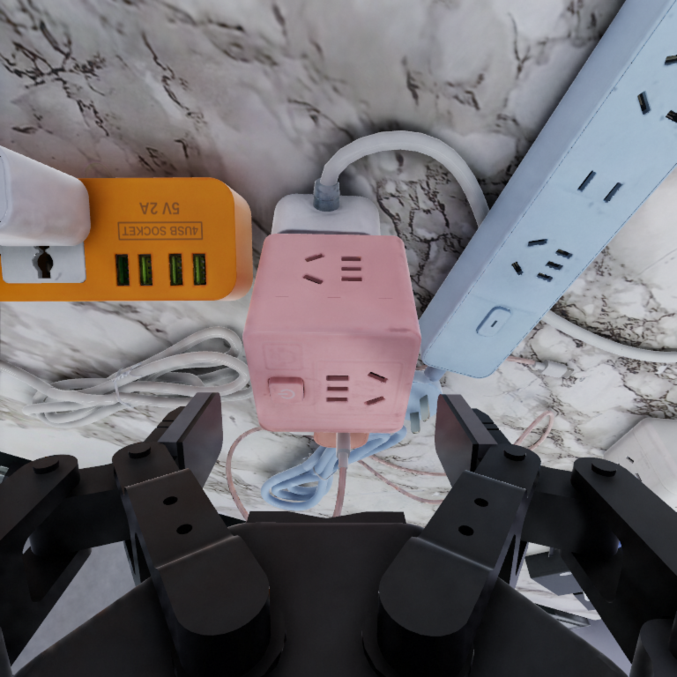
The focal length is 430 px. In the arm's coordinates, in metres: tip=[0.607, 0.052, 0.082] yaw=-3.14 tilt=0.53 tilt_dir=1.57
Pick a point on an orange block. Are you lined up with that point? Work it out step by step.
Orange block: at (193, 247)
Where the gripper would land: (329, 390)
Offset right in the picture ≈ -0.056 m
Offset up in the picture ≈ 0.029 m
Picture right, in the arm's axes = (cos(yaw), sin(yaw)) = (cos(-3.14), sin(-3.14)) = (-1.000, -0.002)
Picture up, in the arm's axes = (-sin(yaw), cos(yaw)) = (0.002, -1.000)
Move = offset right × picture right + offset up × picture up = -0.056 × (-1.000, -0.002) + 0.029 × (0.002, -1.000) = (0.056, -0.029) m
Goal = tip + move = (0.607, 0.052) + (0.056, -0.029) = (0.663, 0.023) m
Length of the move = √(0.056² + (-0.029)²) = 0.063 m
Lined up (within 0.02 m)? 0.063 ≥ 0.02, so no
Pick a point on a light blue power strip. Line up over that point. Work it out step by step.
Light blue power strip: at (569, 165)
Where the gripper would land: (329, 390)
Offset right in the picture ≈ 0.088 m
Offset up in the picture ≈ 0.061 m
Picture right, in the arm's axes = (cos(yaw), sin(yaw)) = (cos(-3.14), sin(-3.14)) = (-1.000, -0.002)
Picture up, in the arm's axes = (-sin(yaw), cos(yaw)) = (0.002, -1.000)
Move = offset right × picture right + offset up × picture up = 0.088 × (-1.000, -0.002) + 0.061 × (0.002, -1.000) = (-0.088, -0.061) m
Goal = tip + move = (0.607, 0.052) + (-0.088, -0.061) = (0.519, -0.009) m
Length of the move = √((-0.088)² + (-0.061)²) = 0.107 m
Already lined up (within 0.02 m)? 0.107 ≥ 0.02, so no
